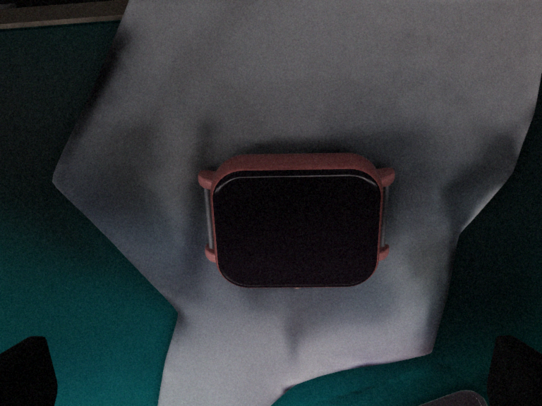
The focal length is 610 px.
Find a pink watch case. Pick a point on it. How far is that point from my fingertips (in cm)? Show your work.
Where the fingertips would meet: pixel (269, 360), depth ≈ 11.7 cm
Pink watch case: pixel (319, 226), depth ≈ 16.5 cm
Forward = object depth − fingertip depth = 16.5 − 11.7 = 4.8 cm
Right of the fingertips ≈ 1.3 cm
Down from the fingertips ≈ -2.4 cm
Distance = √(forward² + right² + down²) = √(4.8² + 1.3² + (-2.4)²) = 5.5 cm
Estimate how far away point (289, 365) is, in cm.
20.3
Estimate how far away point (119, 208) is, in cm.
17.9
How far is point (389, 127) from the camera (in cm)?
16.6
